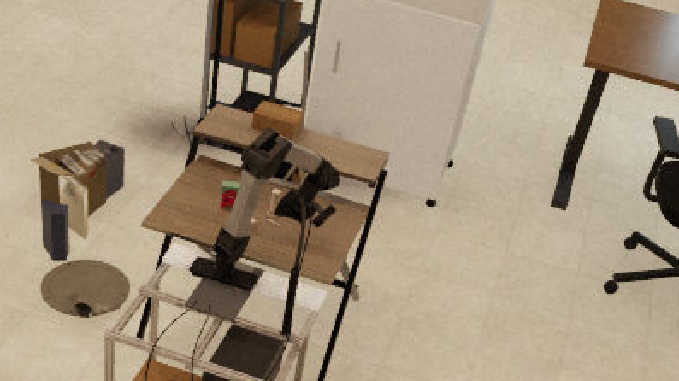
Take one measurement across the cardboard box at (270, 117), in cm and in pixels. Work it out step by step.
Real size ≈ 16.6 cm
Endpoints: (253, 113), (300, 126)
Size in the image = √((300 - 253)² + (126 - 113)²) = 49 px
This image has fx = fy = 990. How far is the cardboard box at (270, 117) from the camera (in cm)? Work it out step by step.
Distance = focal length × real size / size in the image = 990 × 16.6 / 49 = 335.4 cm
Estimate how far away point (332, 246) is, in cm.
312.7
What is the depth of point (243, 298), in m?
2.89
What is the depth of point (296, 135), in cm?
336.3
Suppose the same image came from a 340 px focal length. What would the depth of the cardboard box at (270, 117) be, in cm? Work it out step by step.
Distance = focal length × real size / size in the image = 340 × 16.6 / 49 = 115.2 cm
